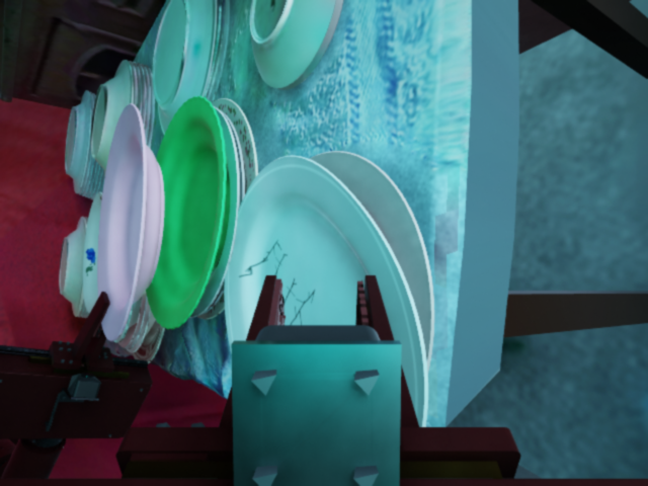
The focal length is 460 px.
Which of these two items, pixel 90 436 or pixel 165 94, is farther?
pixel 165 94

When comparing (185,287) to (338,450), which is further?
(185,287)

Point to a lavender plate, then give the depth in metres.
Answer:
(130, 221), 0.518 metres

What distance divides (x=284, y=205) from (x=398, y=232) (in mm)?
119

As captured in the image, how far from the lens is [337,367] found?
0.239 ft

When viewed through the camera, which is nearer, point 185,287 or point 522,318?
point 522,318

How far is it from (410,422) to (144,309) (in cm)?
56.9

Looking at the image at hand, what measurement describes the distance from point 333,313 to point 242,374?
0.232 meters

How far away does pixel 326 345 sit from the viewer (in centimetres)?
7.3

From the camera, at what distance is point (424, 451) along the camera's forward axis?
97mm

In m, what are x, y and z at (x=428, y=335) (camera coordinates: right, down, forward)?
(0.055, 0.048, 0.239)

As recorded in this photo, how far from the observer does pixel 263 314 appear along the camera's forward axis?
150 millimetres

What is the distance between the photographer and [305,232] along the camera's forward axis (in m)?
0.339

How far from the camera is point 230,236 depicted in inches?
16.12

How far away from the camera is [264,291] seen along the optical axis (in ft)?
0.531

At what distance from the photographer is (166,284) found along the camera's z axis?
51.8 centimetres

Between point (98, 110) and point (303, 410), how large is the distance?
3.085 ft

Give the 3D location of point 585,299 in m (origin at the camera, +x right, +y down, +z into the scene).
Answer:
(0.294, 0.063, 0.514)
